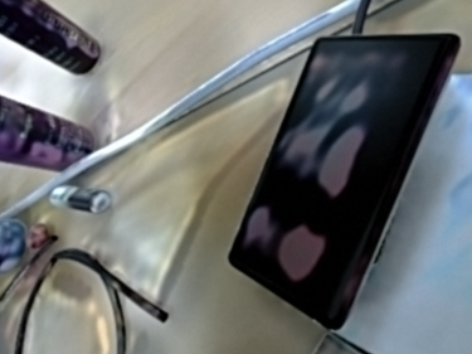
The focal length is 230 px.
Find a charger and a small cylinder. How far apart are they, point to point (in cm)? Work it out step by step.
Charger: at (331, 159), depth ≈ 10.4 cm
Small cylinder: at (101, 202), depth ≈ 19.4 cm
Gap in the image plane ≈ 15.9 cm
Depth gap = 19.4 − 10.4 = 9.0 cm
Total distance = √(gap in the image plane² + depth gap²) = √(15.9² + 9.0²) = 18.3 cm
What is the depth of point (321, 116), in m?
0.113
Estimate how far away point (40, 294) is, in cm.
21.1
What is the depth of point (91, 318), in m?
0.179
